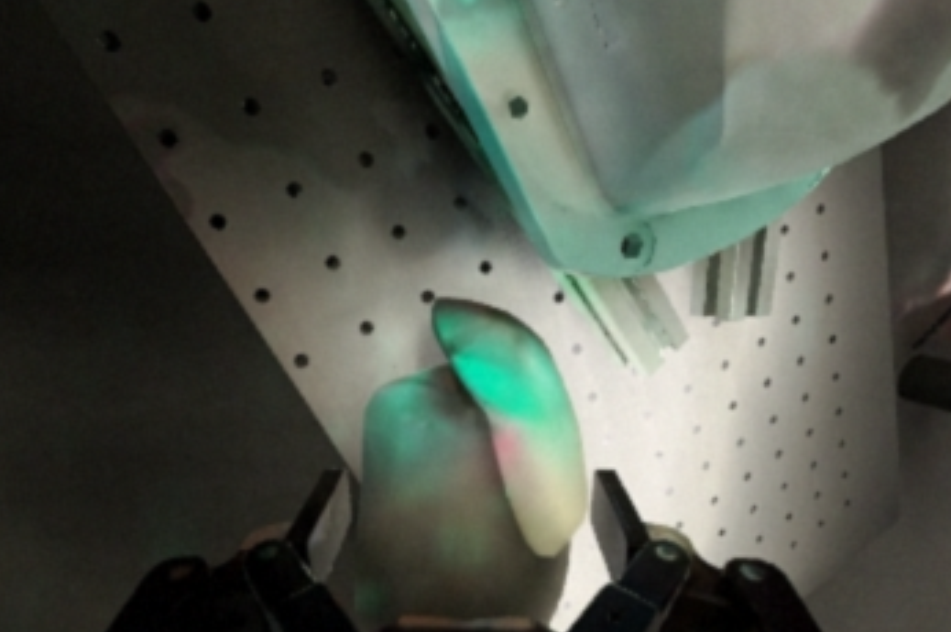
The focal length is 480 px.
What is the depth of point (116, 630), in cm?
9.8
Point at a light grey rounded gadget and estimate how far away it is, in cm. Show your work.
Pixel: (493, 474)
Edges: (362, 467), (585, 467)
Apparent size = 585 − 362 = 223 px
Physical size ≈ 6.3 cm
Distance = focal length × physical size ÷ apparent size = 480 × 6.3 ÷ 223 = 13.6 cm
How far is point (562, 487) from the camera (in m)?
0.121
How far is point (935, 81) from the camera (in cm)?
9.9
